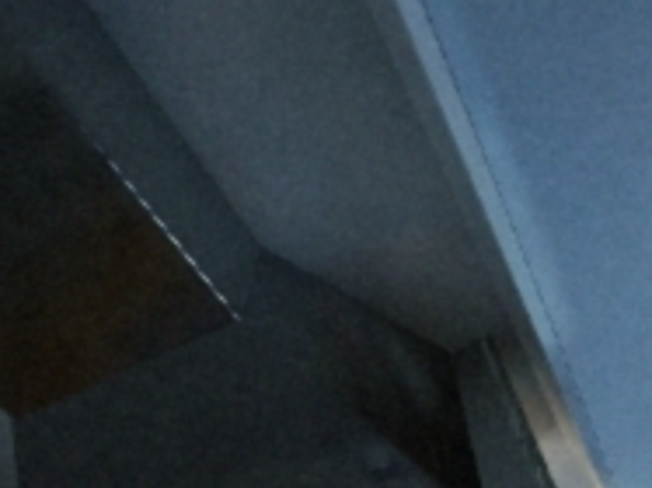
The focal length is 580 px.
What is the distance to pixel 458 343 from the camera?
1.010m

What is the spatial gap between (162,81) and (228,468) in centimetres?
48.4

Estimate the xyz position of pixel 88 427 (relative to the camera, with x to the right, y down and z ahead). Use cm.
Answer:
(-24.7, 22.0, 78.8)

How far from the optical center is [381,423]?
28.30 inches

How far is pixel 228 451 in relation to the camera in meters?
0.744

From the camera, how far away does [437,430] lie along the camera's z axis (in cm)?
77.4

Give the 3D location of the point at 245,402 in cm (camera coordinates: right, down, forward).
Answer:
(-8.0, 19.2, 74.3)

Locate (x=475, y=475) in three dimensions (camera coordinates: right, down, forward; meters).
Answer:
(0.196, 0.311, 0.727)

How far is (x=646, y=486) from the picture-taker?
2.407 feet

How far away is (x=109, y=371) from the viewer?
30.82 inches

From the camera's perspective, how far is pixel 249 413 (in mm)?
741

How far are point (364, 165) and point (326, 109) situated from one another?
8.7cm

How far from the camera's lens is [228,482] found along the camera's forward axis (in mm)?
741

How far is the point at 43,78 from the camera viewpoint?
0.668 metres
